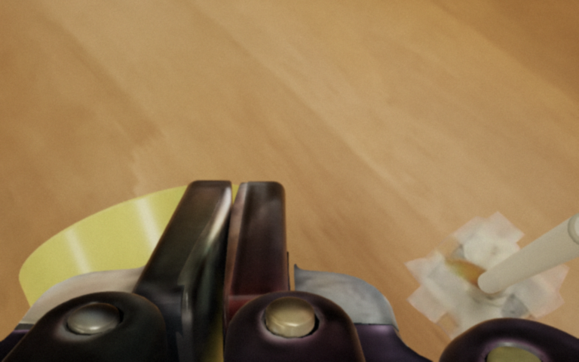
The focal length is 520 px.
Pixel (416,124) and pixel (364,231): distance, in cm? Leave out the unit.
5.1
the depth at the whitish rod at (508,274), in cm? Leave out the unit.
14.5
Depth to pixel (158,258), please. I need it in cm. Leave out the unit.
6.2
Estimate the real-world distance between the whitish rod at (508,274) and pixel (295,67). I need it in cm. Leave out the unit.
13.4
